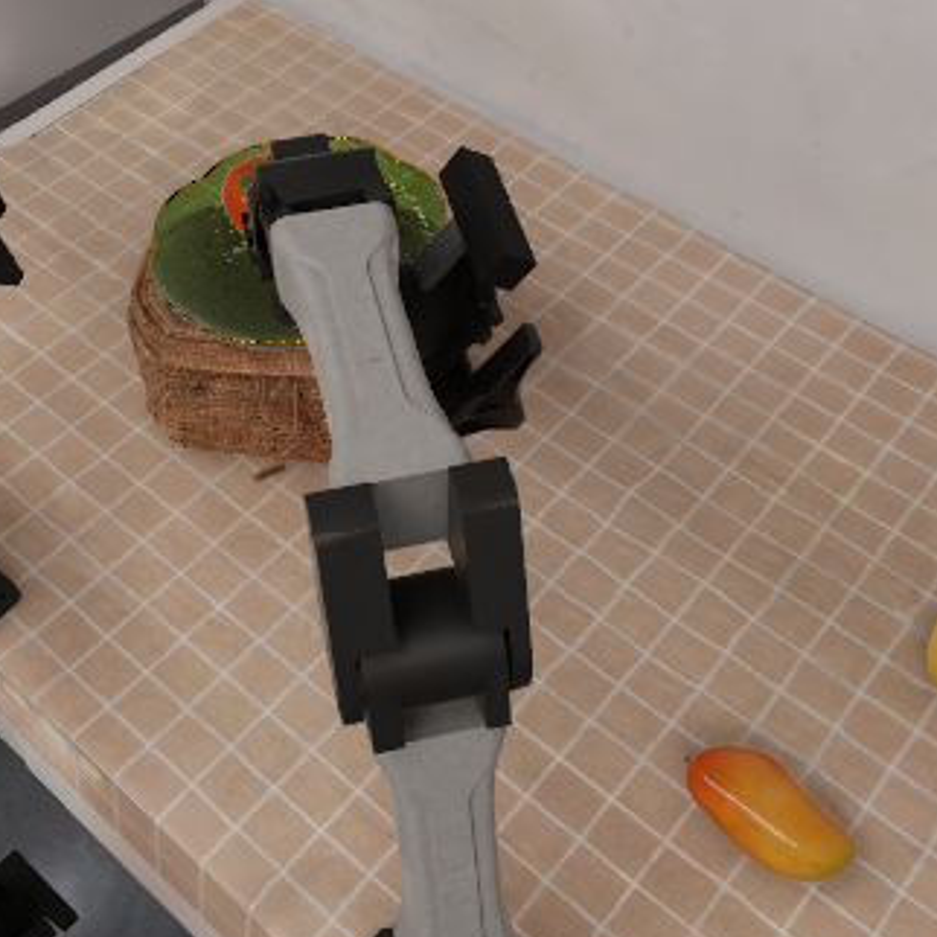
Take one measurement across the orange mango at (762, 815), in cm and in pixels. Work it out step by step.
True size ≈ 6.2 cm
Opposite edges: (733, 845), (797, 781)
Size in pixels = √((797 - 733)² + (845 - 781)²) = 91 px
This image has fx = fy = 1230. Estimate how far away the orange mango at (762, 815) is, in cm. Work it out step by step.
Distance from the camera = focal length × true size / size in pixels = 1230 × 6.2 / 91 = 83.8 cm
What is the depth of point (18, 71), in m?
1.500
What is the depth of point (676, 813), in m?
0.888
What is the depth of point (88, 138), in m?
1.383
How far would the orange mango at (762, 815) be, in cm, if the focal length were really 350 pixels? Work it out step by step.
Distance from the camera = focal length × true size / size in pixels = 350 × 6.2 / 91 = 23.8 cm
